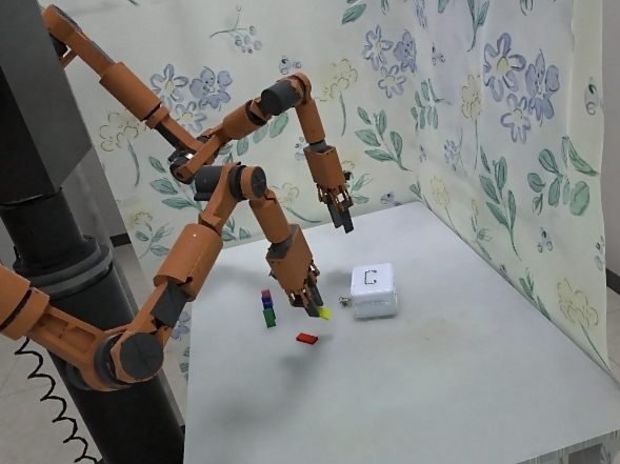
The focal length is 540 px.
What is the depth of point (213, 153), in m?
1.210
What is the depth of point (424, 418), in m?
0.842
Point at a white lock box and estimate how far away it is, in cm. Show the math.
Location: (365, 282)
Edge pixels: (350, 293), (396, 288)
Size in the image = sqrt((396 - 350)**2 + (293 - 288)**2) = 46 px
True size ~ 9.9 cm
Distance from the camera = focal length * true size / size in the image = 540 * 9.9 / 46 = 116.2 cm
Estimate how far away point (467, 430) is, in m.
0.805
